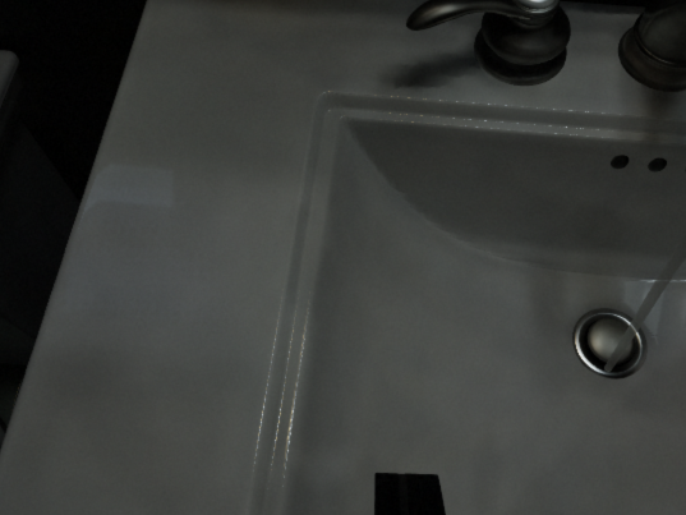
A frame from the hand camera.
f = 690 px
(1) need distance the running water seen at [672, 266] to the spot at [120, 58]
I need it in centimeters.
Solution: ~49.7 centimetres.
(2) Where along the depth axis is the running water seen at [672, 266], counting from the camera (centimeters)?
Solution: ~42.3 centimetres.
(3) From this vantage point, how far off is the spot at [110, 68] (centimeters)?
Solution: ~64.9 centimetres.
